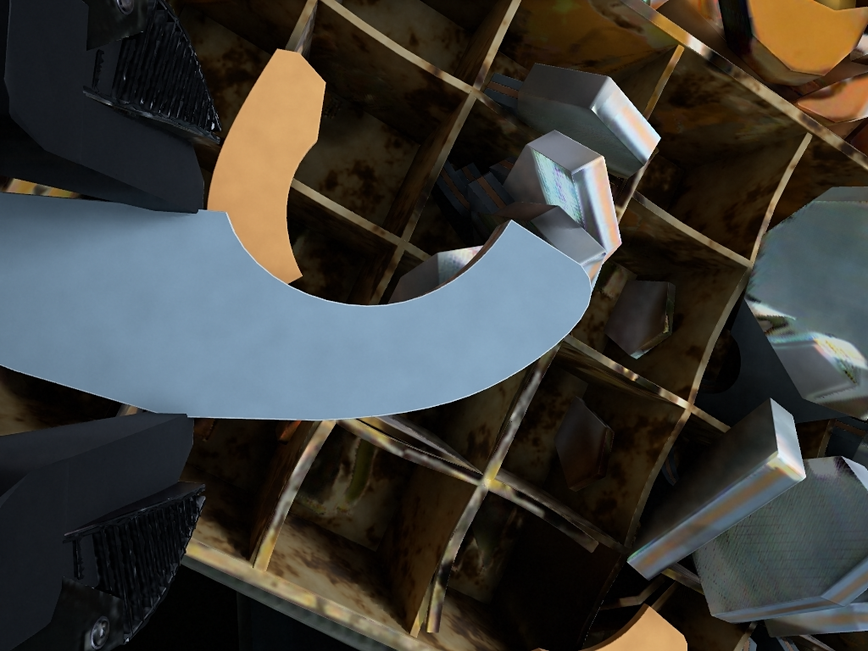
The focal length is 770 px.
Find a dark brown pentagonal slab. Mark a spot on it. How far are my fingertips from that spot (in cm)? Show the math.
Where the fingertips would meet: pixel (192, 313), depth ~ 20.0 cm
Dark brown pentagonal slab: pixel (637, 333), depth ~ 40.4 cm
Ahead = object depth - fingertip depth = 40.4 - 20.0 = 20.4 cm
Right of the fingertips ~ 16.9 cm
Down from the fingertips ~ 0.7 cm
Total distance = sqrt(ahead**2 + right**2 + down**2) = sqrt(20.4**2 + 16.9**2 + 0.7**2) = 26.5 cm
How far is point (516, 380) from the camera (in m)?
0.335
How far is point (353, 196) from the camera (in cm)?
41.3
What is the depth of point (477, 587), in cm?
43.4
